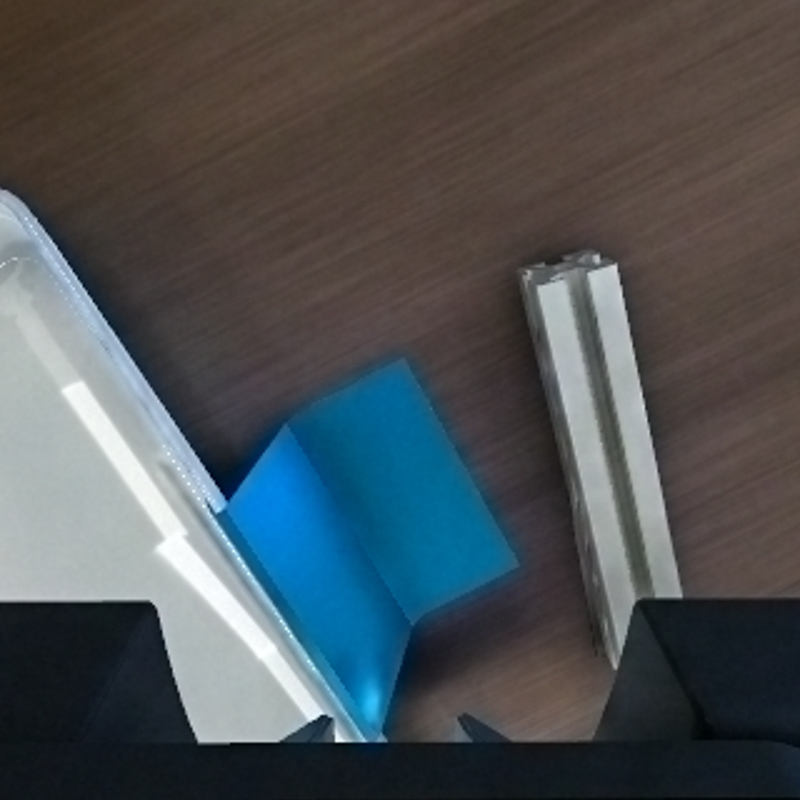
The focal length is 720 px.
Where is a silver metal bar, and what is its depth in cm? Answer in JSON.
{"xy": [611, 431], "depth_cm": 18.0}
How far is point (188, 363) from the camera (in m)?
0.185
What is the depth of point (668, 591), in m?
0.186
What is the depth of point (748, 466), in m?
0.205
